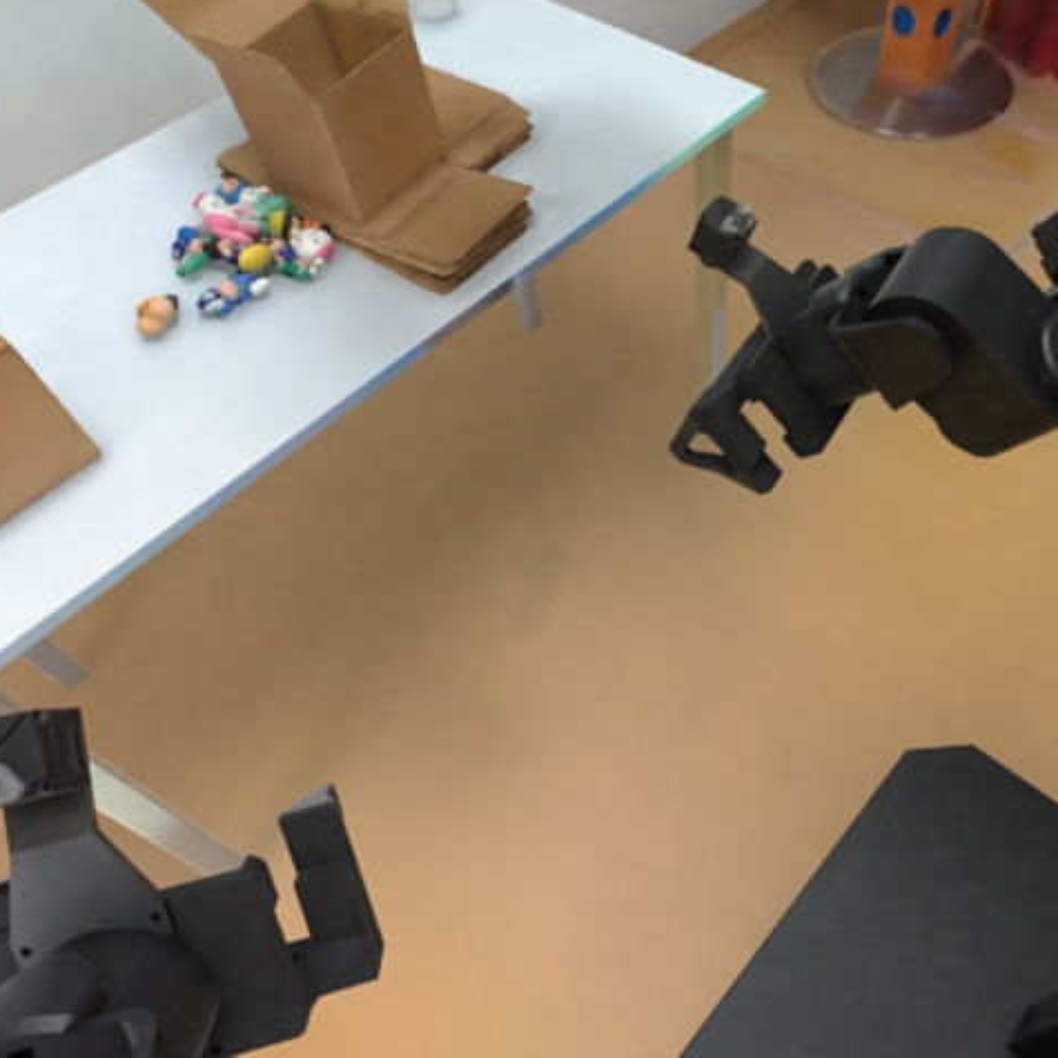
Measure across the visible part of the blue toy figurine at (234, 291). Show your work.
Actual size ~ 6.9 cm
Opposite edges: (205, 310), (258, 277)
Size in the image = sqrt((258 - 205)**2 + (310 - 277)**2) = 62 px
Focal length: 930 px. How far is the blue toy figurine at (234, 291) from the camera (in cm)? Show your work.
Distance from the camera = focal length * actual size / size in the image = 930 * 6.9 / 62 = 103.5 cm
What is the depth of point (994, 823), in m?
1.148
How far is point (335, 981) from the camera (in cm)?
33.1
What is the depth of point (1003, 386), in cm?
43.7
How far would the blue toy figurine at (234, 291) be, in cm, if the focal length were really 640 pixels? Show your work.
Distance from the camera = focal length * actual size / size in the image = 640 * 6.9 / 62 = 71.2 cm
